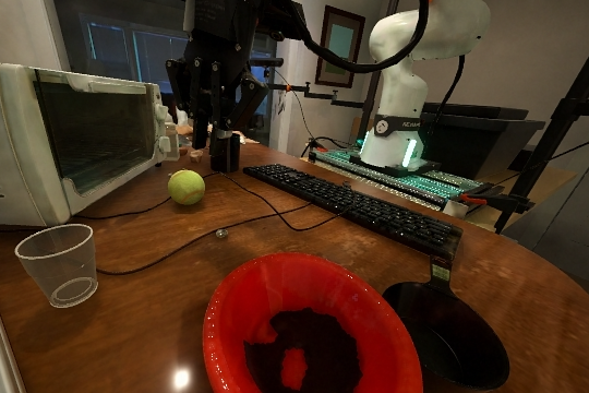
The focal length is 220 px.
Judging from the image, the small clear cup at pixel 58,264 is about 76 millimetres long.
Looking through the camera, the small clear cup at pixel 58,264 is about 183 millimetres away.
The segment joining the black keyboard at pixel 369,217 and the small clear cup at pixel 58,264 has a length of 402 millimetres.
The scene depth at the black keyboard at pixel 369,217 is 381 millimetres.
